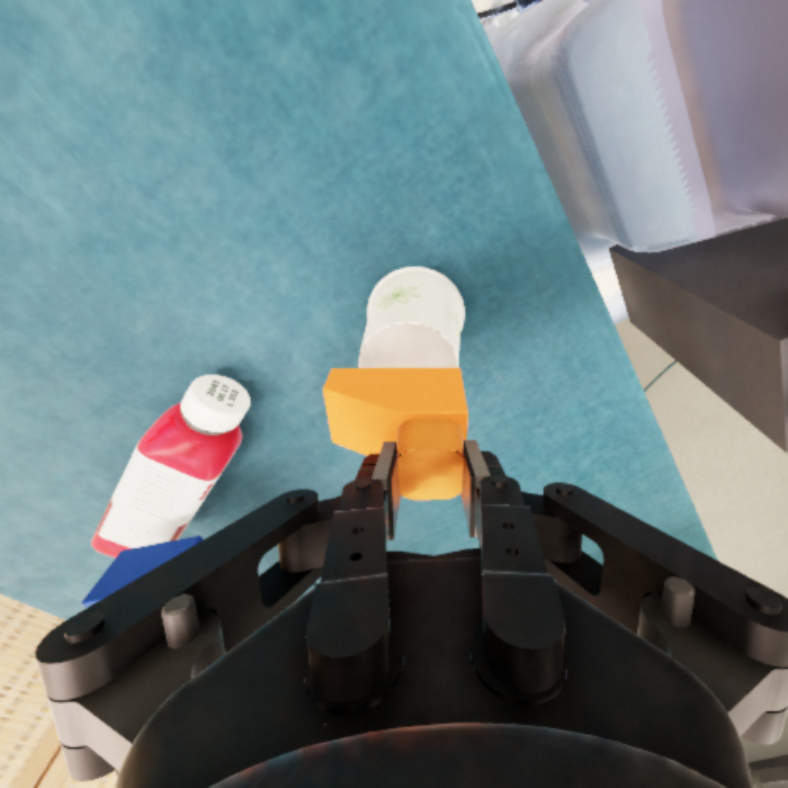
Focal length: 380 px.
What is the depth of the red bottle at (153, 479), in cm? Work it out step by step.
True size ≈ 6.0 cm
Opposite edges: (128, 463), (198, 509)
Size in the image = √((198 - 128)² + (509 - 463)²) = 84 px
Depth = focal length · true size / size in the image = 380 · 6.0 / 84 = 27.1 cm
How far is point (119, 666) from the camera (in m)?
0.063
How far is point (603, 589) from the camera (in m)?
0.093
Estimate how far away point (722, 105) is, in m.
0.305
